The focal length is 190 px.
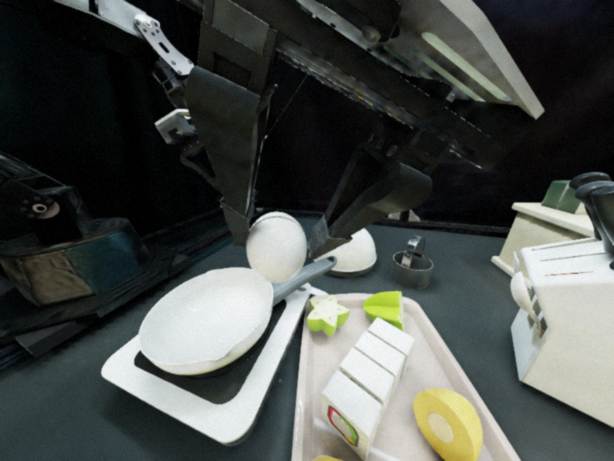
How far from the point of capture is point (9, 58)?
32.2 centimetres

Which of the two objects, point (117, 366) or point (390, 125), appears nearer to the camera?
point (390, 125)

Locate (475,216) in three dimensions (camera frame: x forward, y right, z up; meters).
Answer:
(0.456, 0.409, 0.034)

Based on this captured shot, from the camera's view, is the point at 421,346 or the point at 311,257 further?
the point at 421,346

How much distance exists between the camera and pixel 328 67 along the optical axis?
0.062m

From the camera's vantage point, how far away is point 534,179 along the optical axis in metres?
0.394

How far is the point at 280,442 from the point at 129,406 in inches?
5.48

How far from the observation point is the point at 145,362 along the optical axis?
16.8 cm

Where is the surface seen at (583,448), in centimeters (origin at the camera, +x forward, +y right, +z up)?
(13.4, 19.8, -15.6)

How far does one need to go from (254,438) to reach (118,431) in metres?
0.112

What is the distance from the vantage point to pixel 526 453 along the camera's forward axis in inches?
5.25

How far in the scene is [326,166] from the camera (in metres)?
0.539

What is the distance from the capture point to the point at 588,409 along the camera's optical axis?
145 mm

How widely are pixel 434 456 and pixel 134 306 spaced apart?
1.232 feet

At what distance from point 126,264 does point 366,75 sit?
0.374 meters

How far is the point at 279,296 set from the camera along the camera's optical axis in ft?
0.667

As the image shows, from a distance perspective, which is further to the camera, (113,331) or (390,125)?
(113,331)

